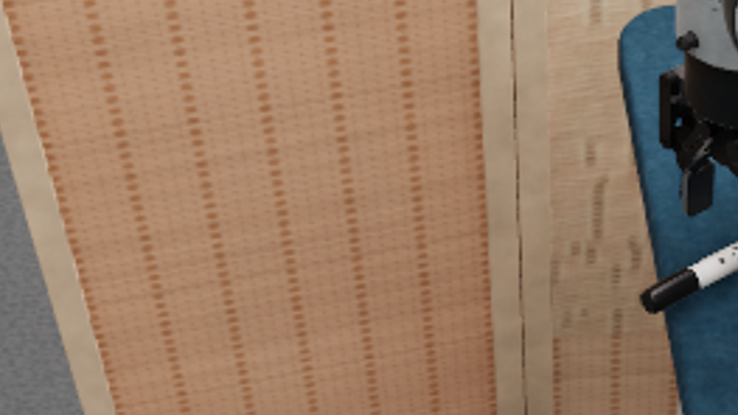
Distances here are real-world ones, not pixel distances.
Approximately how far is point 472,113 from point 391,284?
0.215m

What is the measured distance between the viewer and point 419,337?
68.52 inches

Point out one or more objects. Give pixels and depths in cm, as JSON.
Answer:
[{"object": "white marker", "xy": [658, 293], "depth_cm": 111.9}]

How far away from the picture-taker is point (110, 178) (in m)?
1.537

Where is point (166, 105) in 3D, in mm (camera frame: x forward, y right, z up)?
(1496, -174, 88)

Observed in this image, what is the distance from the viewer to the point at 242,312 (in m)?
1.673

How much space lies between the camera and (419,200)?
1620 mm

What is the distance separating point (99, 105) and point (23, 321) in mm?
797

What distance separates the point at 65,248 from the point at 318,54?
0.974 ft

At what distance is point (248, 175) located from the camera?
156.3 cm

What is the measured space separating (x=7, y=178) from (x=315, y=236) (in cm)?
93.1

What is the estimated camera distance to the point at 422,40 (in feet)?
4.920

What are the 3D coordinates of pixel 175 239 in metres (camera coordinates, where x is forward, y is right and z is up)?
(1.597, -0.178, -0.030)

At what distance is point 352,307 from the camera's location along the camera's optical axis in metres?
1.695

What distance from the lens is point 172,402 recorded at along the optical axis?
1736 millimetres
